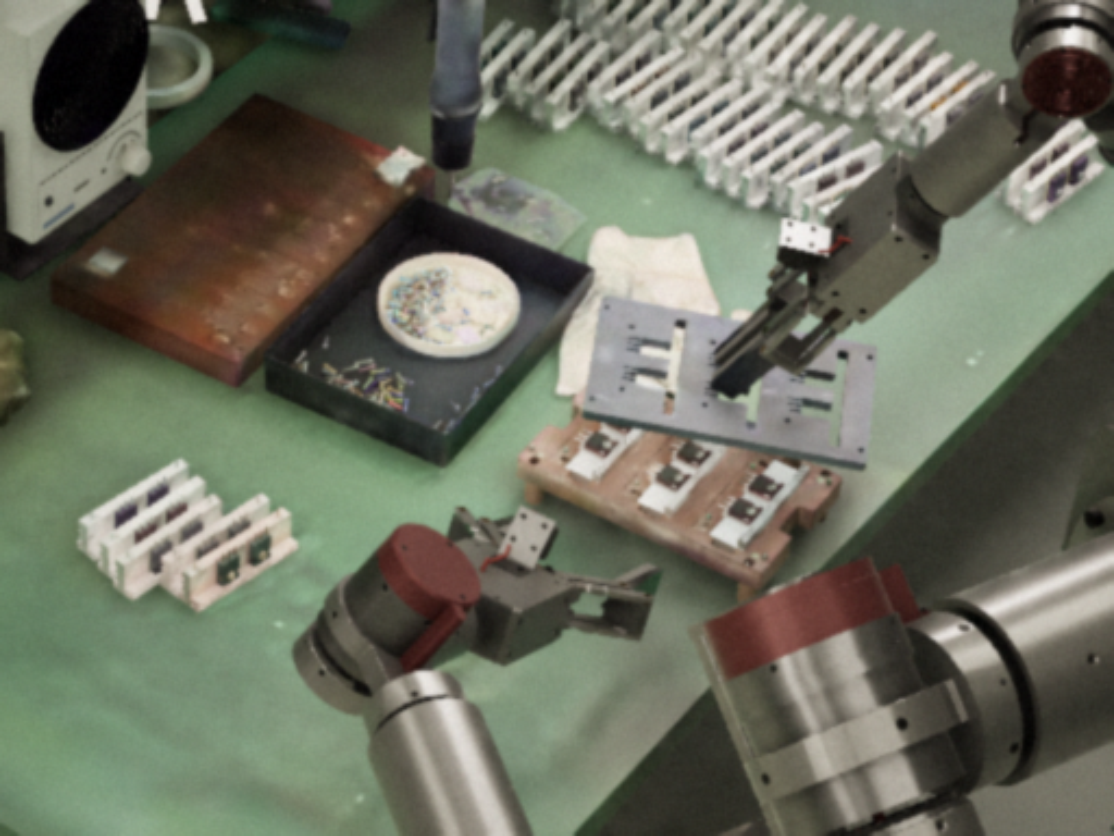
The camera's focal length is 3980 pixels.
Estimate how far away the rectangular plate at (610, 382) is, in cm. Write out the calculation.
True size: about 19.9 cm
Opposite edges: (591, 356), (872, 409)
Size in pixels = sqrt((872 - 591)^2 + (409 - 356)^2) = 286 px
Depth = focal length * true size / size in pixels = 3980 * 19.9 / 286 = 276.9 cm
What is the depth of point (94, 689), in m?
2.657
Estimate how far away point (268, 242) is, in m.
2.969
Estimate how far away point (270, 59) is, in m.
3.176
